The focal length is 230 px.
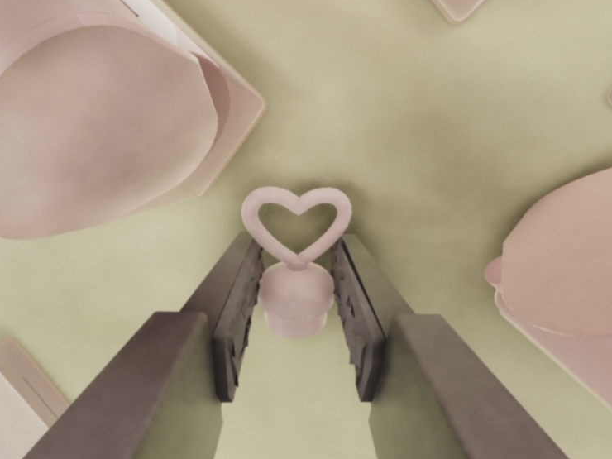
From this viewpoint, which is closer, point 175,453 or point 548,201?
point 175,453

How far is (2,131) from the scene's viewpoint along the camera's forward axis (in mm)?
25

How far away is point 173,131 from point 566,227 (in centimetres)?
9.0

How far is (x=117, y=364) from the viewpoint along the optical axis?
0.96 inches

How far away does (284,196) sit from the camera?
0.059 meters

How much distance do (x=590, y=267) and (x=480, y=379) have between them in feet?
0.144

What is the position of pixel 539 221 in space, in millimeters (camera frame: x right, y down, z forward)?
(62, -2, 64)

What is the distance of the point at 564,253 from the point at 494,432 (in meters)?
0.053

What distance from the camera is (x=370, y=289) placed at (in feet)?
0.153

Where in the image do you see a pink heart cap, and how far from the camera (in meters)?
[290, 303], 0.058 meters

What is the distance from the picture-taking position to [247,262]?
0.055 metres

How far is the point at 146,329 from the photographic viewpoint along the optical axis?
0.029 m

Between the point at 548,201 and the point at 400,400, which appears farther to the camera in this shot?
the point at 548,201

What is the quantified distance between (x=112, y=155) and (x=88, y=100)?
11 millimetres

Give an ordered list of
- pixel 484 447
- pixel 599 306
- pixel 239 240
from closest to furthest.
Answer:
pixel 484 447
pixel 599 306
pixel 239 240

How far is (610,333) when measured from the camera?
39 millimetres

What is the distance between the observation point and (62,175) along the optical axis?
34 millimetres

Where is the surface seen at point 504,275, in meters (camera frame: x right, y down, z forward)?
(0.051, 0.012, 0.061)
